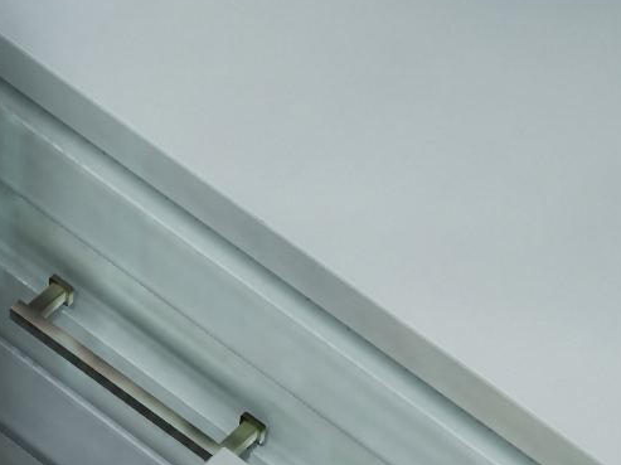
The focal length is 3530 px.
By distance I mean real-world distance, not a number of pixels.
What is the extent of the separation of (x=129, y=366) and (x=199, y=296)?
101 mm

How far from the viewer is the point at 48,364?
6.156 ft

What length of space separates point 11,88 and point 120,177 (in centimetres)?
7.6

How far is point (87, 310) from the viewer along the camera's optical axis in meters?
1.83

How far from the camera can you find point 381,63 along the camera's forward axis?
1.72m

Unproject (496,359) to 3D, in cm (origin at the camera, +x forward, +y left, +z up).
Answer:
(161.2, -8.5, -5.8)

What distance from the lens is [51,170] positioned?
175.7cm

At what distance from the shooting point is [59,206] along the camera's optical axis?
1.77 metres

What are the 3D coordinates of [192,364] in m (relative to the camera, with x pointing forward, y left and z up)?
(1.793, 0.060, -0.067)

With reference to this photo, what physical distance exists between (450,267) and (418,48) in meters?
0.14

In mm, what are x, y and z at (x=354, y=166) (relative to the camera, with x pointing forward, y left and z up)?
(1675, -21, 31)

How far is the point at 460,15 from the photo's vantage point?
1.74 metres

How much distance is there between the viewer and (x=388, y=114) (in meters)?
1.70

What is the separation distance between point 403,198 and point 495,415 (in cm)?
11.9

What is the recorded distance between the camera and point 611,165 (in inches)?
66.59

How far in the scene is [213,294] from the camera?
67.90 inches
